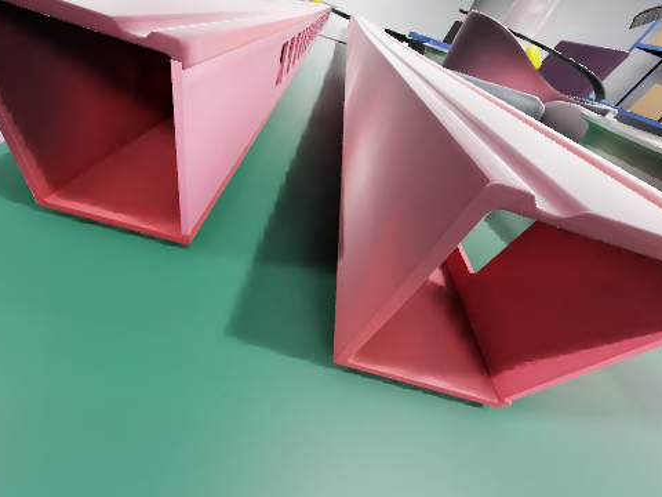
| the long red beam at (419, 180) distance from lens | 4.9 cm |
| pixel (640, 164) distance from lens | 14.1 cm |
| pixel (153, 97) distance from lens | 10.4 cm |
| pixel (487, 362) distance from lens | 8.1 cm |
| pixel (43, 170) distance from lens | 6.1 cm |
| pixel (586, 399) distance from lens | 9.5 cm |
| camera depth of pixel (258, 308) | 7.2 cm |
| dist the long red beam at (419, 180) to pixel (487, 362) | 6.0 cm |
